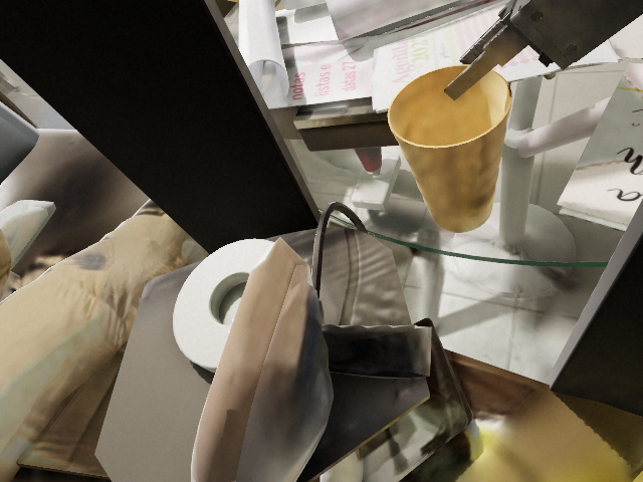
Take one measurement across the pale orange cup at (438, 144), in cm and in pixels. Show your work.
Actual size ≈ 8.6 cm
Edges: (393, 136), (501, 155)
Apparent size = sqrt((501 - 393)^2 + (155 - 136)^2) = 110 px
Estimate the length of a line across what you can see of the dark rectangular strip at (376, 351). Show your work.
Actual size ≈ 2.3 cm
Edges: (376, 325), (376, 377)
Apparent size = 377 - 325 = 52 px
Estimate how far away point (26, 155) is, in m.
1.43
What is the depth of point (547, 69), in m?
0.36
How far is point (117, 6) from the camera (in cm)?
14.8
